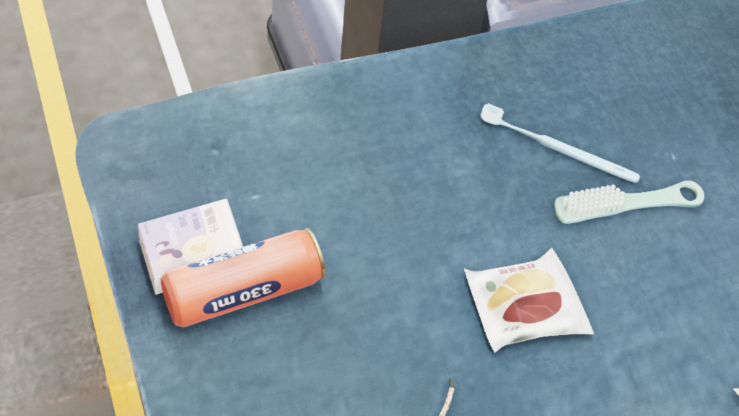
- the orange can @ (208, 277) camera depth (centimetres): 115
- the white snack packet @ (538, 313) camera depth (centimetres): 119
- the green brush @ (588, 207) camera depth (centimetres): 127
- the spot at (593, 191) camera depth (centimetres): 128
